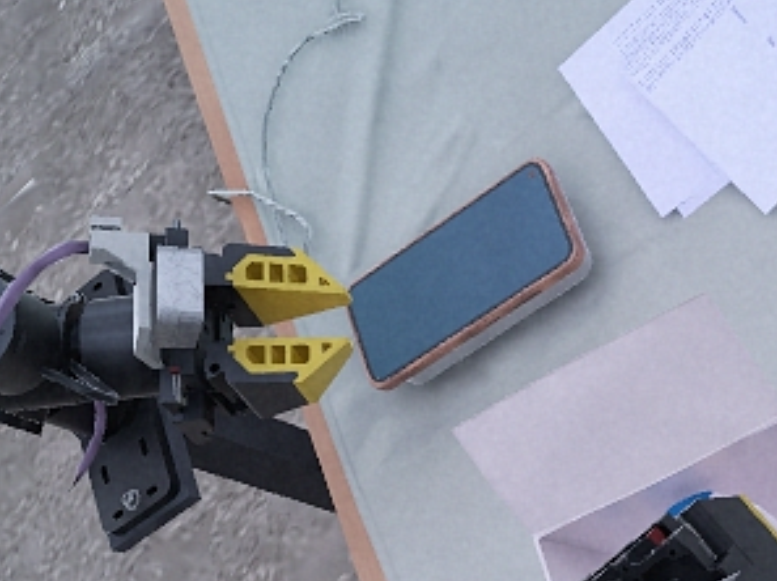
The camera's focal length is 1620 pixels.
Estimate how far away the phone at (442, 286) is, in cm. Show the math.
Physical size ≈ 16.3 cm
Edges: (355, 343), (567, 205)
Apparent size = √((567 − 355)² + (343 − 205)²) = 253 px
Distance = focal length × physical size ÷ apparent size = 1620 × 16.3 ÷ 253 = 104.4 cm
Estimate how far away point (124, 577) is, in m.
2.016
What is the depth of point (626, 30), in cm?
100.1
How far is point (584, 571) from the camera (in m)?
0.801
